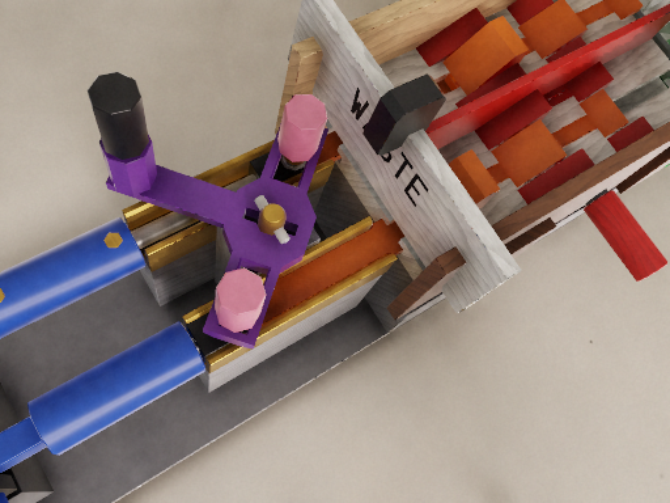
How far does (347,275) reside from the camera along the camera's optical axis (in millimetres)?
262

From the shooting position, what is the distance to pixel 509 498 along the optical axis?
32.6cm

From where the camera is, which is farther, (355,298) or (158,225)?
(355,298)

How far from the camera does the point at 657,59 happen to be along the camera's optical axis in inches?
12.84

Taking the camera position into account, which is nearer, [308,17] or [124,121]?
[124,121]

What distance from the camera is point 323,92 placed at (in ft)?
0.888

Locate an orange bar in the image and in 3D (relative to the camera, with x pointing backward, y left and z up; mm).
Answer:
(475, 62), at (-294, -63, 85)

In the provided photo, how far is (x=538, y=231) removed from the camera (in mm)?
263

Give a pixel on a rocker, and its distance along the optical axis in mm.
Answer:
(121, 147), 209 mm

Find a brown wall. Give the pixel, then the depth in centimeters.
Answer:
[575,189], 25.2 centimeters

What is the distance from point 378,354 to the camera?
0.338 meters

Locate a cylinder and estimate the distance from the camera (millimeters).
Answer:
(49, 422), 218 millimeters

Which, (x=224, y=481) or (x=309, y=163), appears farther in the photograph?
(x=224, y=481)

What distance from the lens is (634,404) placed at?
35.5 centimetres

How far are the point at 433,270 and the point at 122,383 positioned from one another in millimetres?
117

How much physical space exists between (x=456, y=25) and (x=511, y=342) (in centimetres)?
16.7

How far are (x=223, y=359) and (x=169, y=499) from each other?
0.099 m

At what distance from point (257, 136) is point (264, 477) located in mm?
182

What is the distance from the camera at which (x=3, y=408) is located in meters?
0.271

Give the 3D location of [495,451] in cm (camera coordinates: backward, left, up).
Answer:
(-33.2, -8.2, -10.2)

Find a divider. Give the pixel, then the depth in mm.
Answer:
(501, 102), 276 mm

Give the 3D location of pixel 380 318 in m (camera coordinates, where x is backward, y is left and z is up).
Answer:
(-0.332, -0.023, -0.034)
